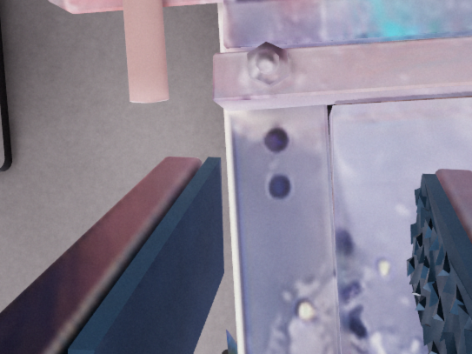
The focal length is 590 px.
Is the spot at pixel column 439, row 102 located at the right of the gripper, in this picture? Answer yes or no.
Yes.

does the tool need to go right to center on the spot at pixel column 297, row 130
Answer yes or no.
No.

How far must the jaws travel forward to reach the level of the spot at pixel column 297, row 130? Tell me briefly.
135 mm or so.

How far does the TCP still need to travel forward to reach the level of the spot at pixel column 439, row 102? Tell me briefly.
Looks like 130 mm.

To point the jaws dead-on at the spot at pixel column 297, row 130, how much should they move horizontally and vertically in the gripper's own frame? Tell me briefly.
Shift 11 mm left and 17 mm down.

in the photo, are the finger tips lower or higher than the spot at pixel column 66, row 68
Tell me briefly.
The finger tips are lower in the photo.

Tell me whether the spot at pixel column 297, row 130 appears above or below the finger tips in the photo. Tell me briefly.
In the photo, the spot at pixel column 297, row 130 is above the finger tips.

